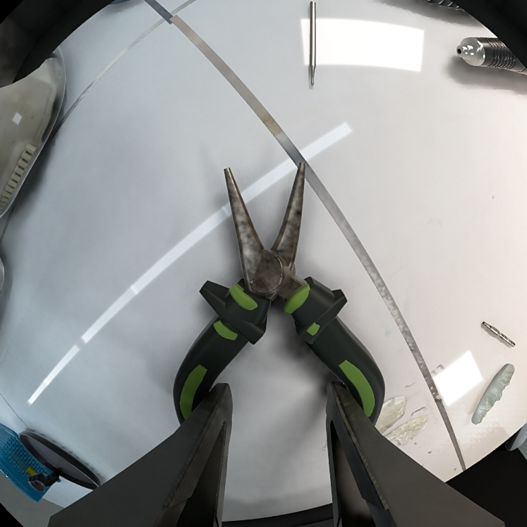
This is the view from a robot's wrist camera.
For this frame, decide whether the end effector is aligned with the spot at (305, 101) to within 51 millimeters. True or false?
Answer:
False
For this frame, decide whether the end effector is aligned with the spot at (221, 74) to within 48 millimeters. True or false?
Answer:
False
Is the thin metal rod at (311, 38) positioned less than 70 millimeters from the arm's fingertips? True or false?
Answer:
False
How far ahead of the fingertips is the spot at (109, 105), measured along the gripper's pointing direction? Tell me briefly.
Answer:
About 27 millimeters, forward only.
